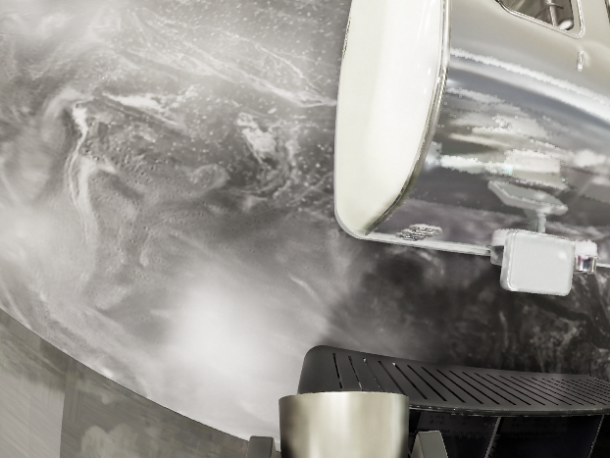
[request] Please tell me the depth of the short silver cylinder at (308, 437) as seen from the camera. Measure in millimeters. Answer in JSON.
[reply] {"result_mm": 89}
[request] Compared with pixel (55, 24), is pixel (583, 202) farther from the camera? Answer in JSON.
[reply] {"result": false}
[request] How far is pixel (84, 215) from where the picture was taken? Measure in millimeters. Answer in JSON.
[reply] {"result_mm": 265}
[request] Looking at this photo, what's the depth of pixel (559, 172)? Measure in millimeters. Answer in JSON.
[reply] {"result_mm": 98}
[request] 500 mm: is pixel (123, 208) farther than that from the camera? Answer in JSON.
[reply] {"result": false}
